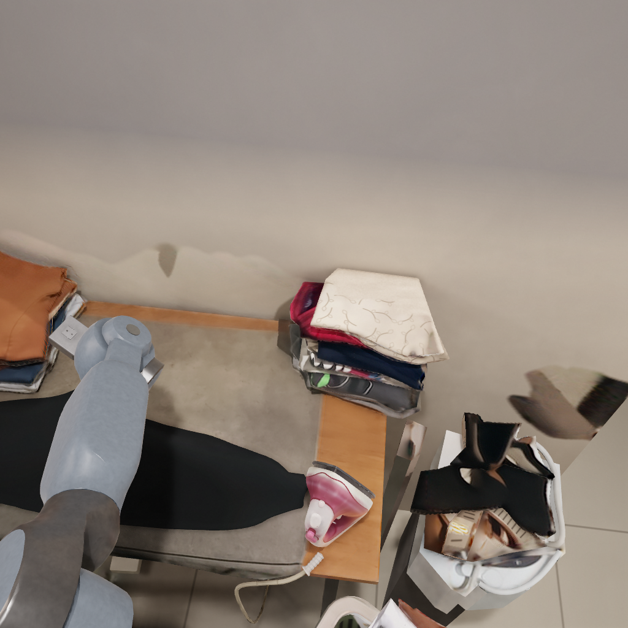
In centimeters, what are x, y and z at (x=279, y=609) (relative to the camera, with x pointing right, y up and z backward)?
(-9.8, -83.8, -176.4)

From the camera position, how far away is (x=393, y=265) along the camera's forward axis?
105.7 cm

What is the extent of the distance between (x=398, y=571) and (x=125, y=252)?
100.8 cm

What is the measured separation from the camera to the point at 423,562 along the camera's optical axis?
1.20 metres

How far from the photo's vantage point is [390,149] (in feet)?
2.85

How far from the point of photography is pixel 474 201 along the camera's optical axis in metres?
0.92

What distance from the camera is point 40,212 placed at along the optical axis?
3.460 feet

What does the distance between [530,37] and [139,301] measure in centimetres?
83.4

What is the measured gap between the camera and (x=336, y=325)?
3.282 feet

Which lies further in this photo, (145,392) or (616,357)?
(616,357)

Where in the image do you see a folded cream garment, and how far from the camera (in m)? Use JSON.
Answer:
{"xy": [411, 338], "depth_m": 0.993}

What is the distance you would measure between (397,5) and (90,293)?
0.80 meters

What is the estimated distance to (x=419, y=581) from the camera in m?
1.29

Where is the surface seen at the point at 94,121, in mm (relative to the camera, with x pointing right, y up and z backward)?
(-314, 275, -890)

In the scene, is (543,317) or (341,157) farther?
(543,317)

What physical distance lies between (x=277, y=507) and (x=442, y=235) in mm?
510

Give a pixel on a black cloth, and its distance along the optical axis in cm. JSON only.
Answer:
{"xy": [532, 517], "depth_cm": 114.4}

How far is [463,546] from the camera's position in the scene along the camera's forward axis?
3.723 ft
